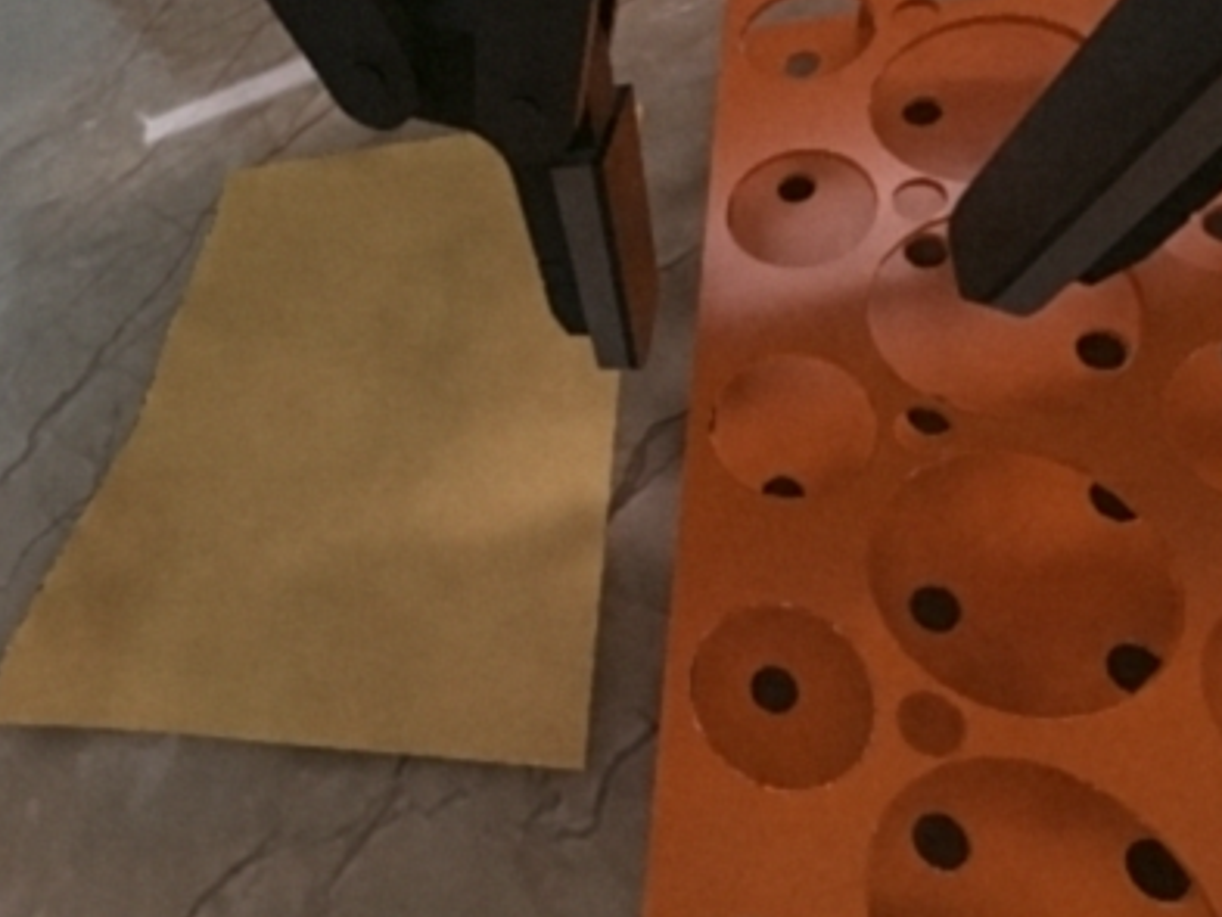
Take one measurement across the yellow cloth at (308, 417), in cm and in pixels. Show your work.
Physical size ≈ 17.1 cm
Endpoints: (284, 742), (329, 152)
Size in pixels = √((329 − 284)² + (742 − 152)²) = 592 px
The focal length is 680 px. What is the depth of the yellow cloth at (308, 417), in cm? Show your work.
Distance = focal length × physical size / size in pixels = 680 × 17.1 / 592 = 19.6 cm
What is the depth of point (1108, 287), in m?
0.12
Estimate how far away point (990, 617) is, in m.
0.11
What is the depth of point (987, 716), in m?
0.08
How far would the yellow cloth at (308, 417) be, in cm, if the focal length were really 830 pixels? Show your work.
Distance = focal length × physical size / size in pixels = 830 × 17.1 / 592 = 24.0 cm
